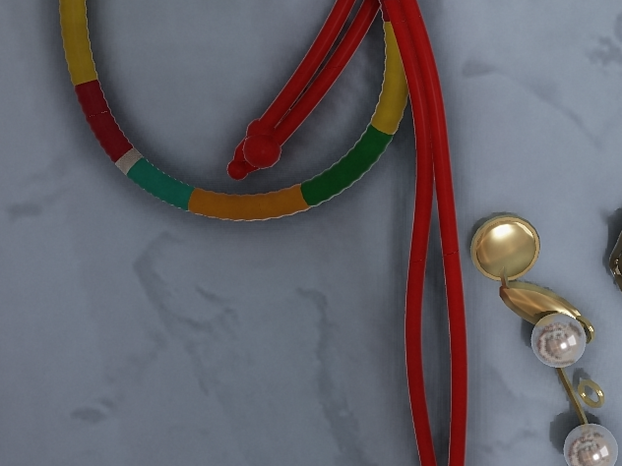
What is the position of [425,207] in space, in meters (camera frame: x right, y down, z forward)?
(0.013, -0.003, 0.144)

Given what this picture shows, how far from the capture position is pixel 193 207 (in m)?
0.152

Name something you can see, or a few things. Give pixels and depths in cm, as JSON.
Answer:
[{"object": "red rainbow string bracelet", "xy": [265, 152], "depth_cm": 15.0}]

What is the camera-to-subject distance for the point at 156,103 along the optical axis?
6.12 inches

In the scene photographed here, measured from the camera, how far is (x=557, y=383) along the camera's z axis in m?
0.156

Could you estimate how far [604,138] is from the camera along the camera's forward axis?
0.486 ft

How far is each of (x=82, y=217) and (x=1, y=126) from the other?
1.4cm

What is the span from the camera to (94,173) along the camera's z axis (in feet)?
0.521

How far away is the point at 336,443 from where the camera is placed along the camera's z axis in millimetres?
162

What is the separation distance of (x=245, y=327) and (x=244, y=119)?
0.084 feet

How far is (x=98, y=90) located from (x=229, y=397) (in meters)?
0.041

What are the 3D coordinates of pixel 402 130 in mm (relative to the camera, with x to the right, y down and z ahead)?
(11, -12, 152)

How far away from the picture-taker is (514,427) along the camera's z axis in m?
0.158

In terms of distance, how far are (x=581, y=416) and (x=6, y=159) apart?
0.248 feet

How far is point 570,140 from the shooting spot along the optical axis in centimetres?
14.9
